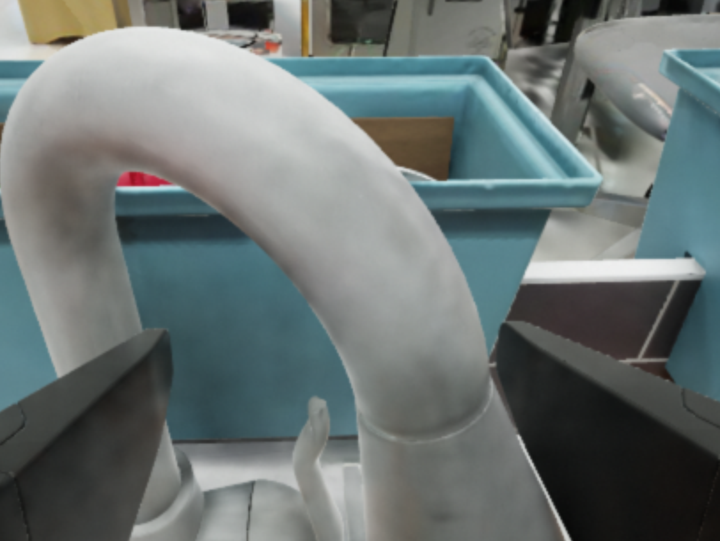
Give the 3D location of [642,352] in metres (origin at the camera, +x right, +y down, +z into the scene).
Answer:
(0.120, 0.034, 0.261)

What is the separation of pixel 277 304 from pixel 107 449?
98 mm

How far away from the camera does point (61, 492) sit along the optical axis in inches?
2.57

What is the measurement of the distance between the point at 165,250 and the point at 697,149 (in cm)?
19.8

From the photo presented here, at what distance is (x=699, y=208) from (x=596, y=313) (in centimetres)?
5.4

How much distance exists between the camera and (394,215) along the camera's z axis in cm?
6.6

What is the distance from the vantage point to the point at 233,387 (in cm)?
19.9

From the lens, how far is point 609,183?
1.658m

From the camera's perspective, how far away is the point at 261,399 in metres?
0.206

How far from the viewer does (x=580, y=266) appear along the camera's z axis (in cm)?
23.4

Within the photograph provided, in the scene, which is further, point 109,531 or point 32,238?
point 32,238

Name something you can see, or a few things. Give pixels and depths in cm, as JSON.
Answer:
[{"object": "grey faucet spout", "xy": [199, 107], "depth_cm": 6.4}, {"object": "grey faucet lever", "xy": [313, 517], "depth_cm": 18.5}]

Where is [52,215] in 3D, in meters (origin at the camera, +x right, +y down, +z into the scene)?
(-0.054, -0.010, 0.097)

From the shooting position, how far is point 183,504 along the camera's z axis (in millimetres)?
176

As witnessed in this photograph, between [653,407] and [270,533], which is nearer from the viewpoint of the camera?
[653,407]

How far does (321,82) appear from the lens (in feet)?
0.718

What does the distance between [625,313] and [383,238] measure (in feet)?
0.685

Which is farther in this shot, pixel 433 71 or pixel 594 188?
pixel 433 71
